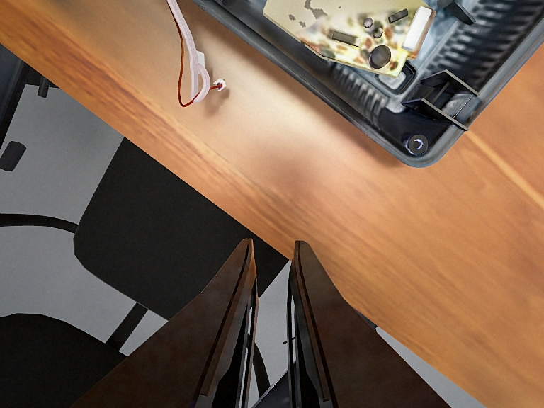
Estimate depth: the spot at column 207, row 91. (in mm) 192 millimetres
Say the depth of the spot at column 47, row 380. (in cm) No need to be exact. 47 centimetres
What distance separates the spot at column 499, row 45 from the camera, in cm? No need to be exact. 19 centimetres
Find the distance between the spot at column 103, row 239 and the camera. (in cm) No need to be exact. 60 centimetres
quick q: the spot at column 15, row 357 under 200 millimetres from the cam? No
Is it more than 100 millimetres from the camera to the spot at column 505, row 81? Yes
